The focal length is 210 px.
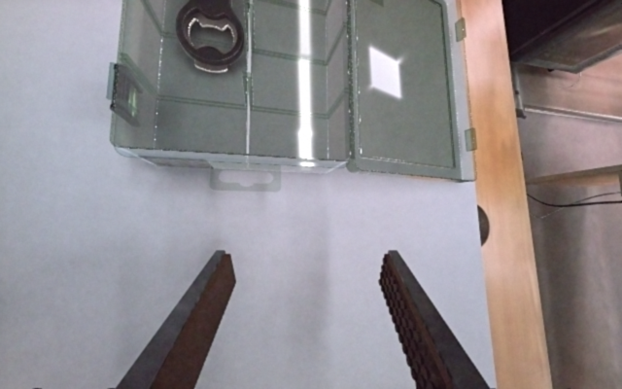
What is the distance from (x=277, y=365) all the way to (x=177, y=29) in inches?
9.61

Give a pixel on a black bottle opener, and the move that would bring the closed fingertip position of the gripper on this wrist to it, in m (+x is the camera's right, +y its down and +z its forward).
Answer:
(202, 11), offset (-0.075, -0.163, 0.031)

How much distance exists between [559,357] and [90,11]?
6.472 feet

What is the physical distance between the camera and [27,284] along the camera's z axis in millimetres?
122

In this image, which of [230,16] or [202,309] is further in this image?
[230,16]

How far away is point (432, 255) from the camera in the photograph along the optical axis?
19.1 centimetres

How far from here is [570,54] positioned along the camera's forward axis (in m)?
1.09

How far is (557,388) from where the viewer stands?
1.07 meters

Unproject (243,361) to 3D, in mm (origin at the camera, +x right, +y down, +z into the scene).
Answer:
(-46, 114, 145)

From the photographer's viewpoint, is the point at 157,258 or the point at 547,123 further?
the point at 547,123

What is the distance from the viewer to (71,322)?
4.93 inches

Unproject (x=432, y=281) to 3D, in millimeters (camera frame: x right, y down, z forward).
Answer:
(108, 77, 188)

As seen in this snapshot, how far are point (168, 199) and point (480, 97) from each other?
344 millimetres

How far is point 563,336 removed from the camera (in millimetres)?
1118

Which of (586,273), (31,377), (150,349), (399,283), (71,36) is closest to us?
(150,349)

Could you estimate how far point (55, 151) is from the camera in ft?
0.43

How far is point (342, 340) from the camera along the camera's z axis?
163mm

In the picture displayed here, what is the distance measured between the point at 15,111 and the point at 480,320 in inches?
15.03
